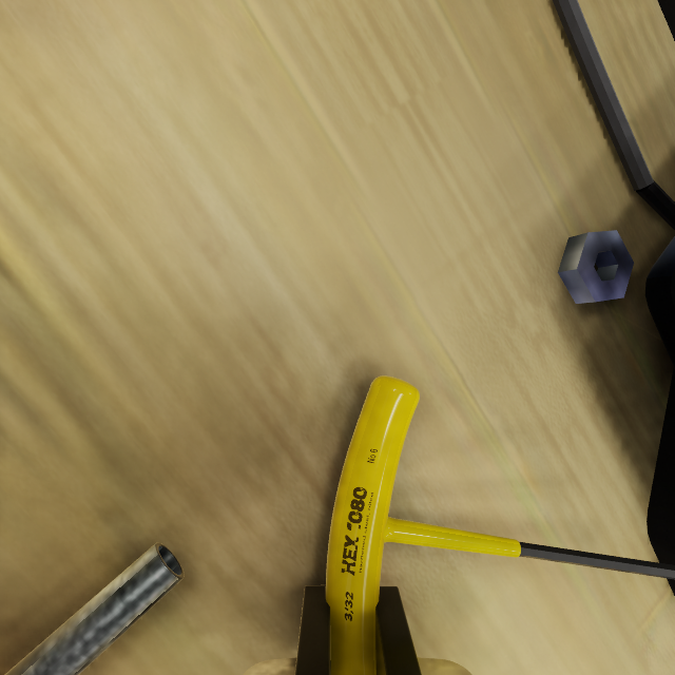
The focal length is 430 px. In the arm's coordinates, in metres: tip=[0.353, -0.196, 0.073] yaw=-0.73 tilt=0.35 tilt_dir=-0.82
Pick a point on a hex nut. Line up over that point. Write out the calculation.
Hex nut: at (614, 283)
Where the gripper would land: (342, 606)
Offset right in the picture ~ 0.099 m
Offset up in the picture ~ 0.099 m
Picture right, in the arm's axes = (cos(yaw), sin(yaw)) = (cos(-0.73), sin(-0.73)) = (0.745, -0.667)
Picture up, in the arm's axes = (-sin(yaw), cos(yaw)) = (0.667, 0.745)
Move = offset right * picture right + offset up * picture up = 0.099 * (0.745, -0.667) + 0.099 * (0.667, 0.745) = (0.140, 0.008) m
New position = tip + move = (0.353, -0.196) + (0.140, 0.008) = (0.493, -0.188) m
Length of the move = sqrt(0.140**2 + 0.008**2) = 0.140 m
Lined up already (within 0.02 m)? 0.140 >= 0.02, so no
